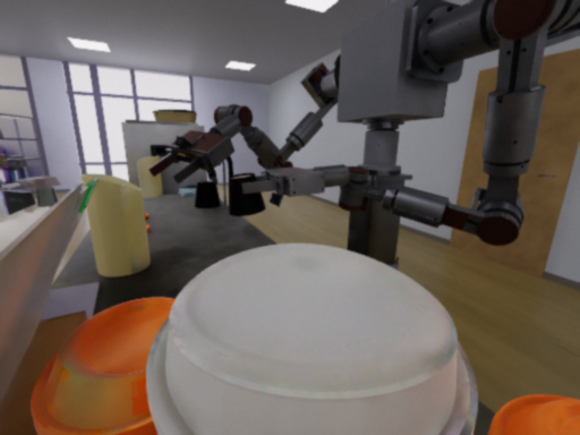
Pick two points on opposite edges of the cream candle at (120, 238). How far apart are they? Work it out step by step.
Actual size ≈ 15.6 cm
Edges: (110, 175), (127, 275)
Size in the image = √((127 − 110)² + (275 − 175)²) = 101 px
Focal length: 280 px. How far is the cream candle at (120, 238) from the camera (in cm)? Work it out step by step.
Distance = focal length × actual size ÷ size in the image = 280 × 15.6 ÷ 101 = 43.2 cm
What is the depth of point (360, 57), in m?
0.80
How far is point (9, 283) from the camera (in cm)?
10.6
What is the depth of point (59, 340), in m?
0.24
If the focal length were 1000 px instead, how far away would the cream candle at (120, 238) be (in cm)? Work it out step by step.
Distance = focal length × actual size ÷ size in the image = 1000 × 15.6 ÷ 101 = 154.5 cm
